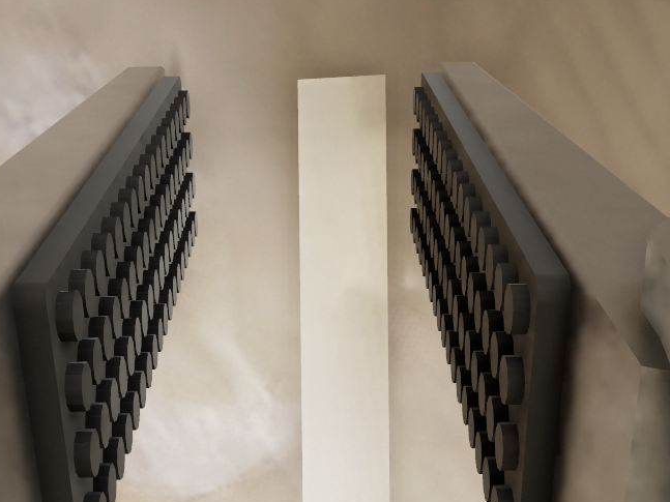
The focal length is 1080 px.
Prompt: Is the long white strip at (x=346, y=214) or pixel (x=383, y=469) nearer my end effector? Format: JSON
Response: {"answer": "long white strip at (x=346, y=214)"}

